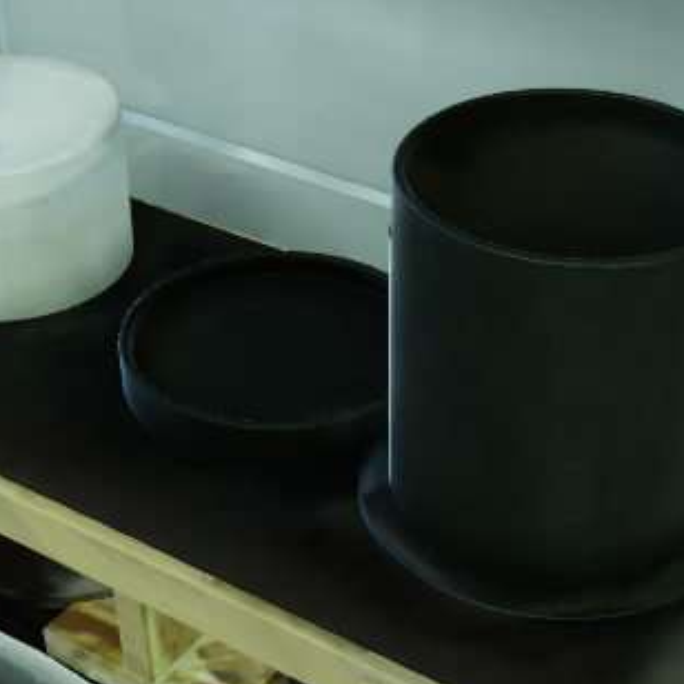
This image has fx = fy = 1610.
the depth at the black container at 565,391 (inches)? around 11.2 inches
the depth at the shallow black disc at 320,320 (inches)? around 15.3 inches
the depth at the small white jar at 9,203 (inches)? around 15.0 inches
